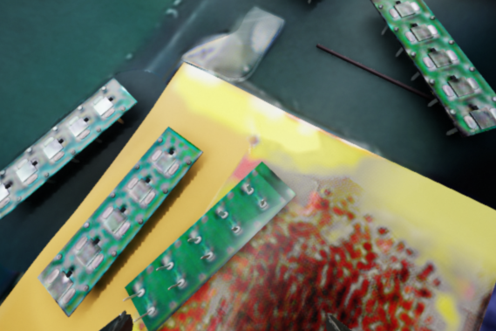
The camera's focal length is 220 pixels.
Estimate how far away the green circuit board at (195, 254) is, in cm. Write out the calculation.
Actual size ≈ 15.4 cm
Edge pixels: (137, 311), (277, 176)
Size in pixels = √((277 − 137)² + (311 − 176)²) = 194 px
Depth = focal length × actual size ÷ size in pixels = 220 × 15.4 ÷ 194 = 17.5 cm
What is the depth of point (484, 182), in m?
0.183
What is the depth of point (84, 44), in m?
0.279
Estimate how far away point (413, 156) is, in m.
0.195
